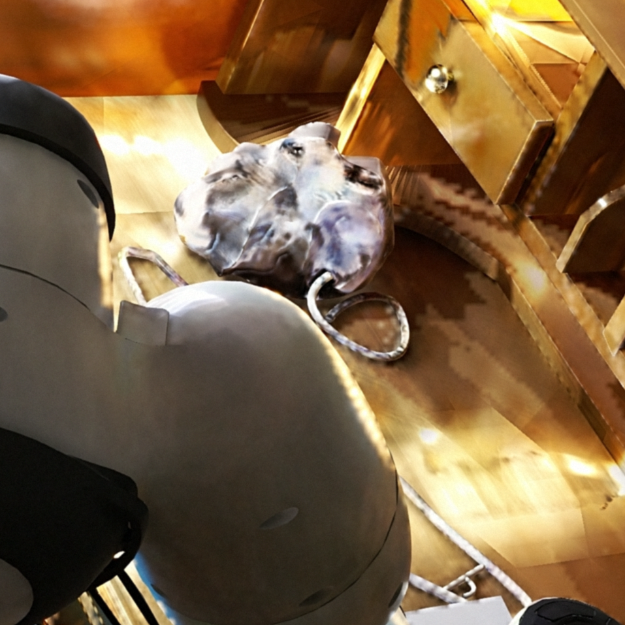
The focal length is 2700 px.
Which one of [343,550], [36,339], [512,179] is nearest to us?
[36,339]

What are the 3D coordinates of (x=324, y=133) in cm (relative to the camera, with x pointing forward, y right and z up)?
(210.7, 1.0, 13.9)

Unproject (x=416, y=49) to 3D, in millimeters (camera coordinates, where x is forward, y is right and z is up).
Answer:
(2082, 80, 203)

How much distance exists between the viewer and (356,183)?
2082 millimetres

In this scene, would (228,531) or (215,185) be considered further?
(215,185)

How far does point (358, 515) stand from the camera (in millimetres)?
1016

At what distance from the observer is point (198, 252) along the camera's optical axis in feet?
6.90

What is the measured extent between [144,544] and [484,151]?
1.06m

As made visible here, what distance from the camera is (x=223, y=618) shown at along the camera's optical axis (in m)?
1.03

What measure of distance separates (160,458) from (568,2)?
97.7 cm

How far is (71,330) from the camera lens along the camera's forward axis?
0.94 metres

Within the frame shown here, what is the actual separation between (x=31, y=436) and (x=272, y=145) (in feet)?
3.88

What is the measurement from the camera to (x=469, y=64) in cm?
202.7

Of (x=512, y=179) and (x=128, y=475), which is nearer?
(x=128, y=475)

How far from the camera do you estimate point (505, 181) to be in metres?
2.00

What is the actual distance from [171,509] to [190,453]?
1.00 inches

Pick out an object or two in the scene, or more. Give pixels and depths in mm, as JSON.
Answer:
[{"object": "thin bent white cord", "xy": [415, 580], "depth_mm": 1915}]

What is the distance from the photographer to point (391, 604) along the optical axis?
1.07m
